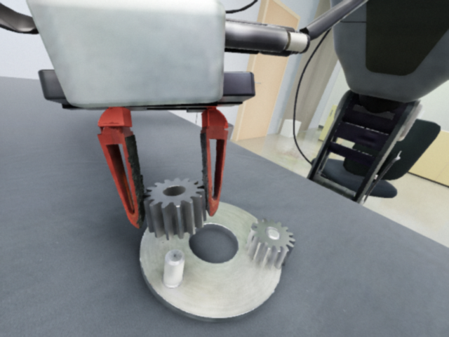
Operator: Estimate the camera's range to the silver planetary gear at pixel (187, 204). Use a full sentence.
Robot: In this image, the depth of the silver planetary gear at pixel (187, 204) is roughly 4.9 in.
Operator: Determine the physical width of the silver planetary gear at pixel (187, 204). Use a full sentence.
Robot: The real width of the silver planetary gear at pixel (187, 204) is roughly 1.6 in.
